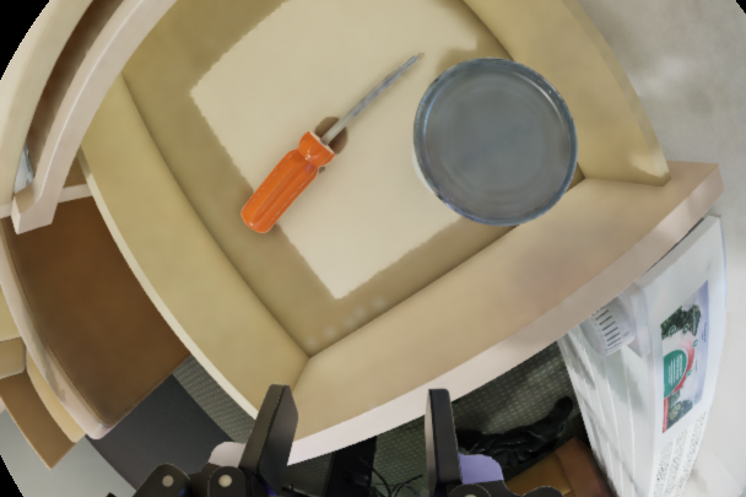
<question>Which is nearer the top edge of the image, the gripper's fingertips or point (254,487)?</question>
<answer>The gripper's fingertips</answer>
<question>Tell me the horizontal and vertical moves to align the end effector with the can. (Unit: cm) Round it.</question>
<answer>Right 7 centimeters; up 9 centimeters</answer>
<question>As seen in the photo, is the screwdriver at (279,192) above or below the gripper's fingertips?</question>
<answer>Above</answer>
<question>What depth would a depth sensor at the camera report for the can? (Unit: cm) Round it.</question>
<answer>12 centimeters</answer>
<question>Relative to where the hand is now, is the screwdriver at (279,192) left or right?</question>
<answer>Left</answer>
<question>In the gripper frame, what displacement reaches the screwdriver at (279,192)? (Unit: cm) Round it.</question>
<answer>Left 7 centimeters; up 5 centimeters; forward 14 centimeters</answer>
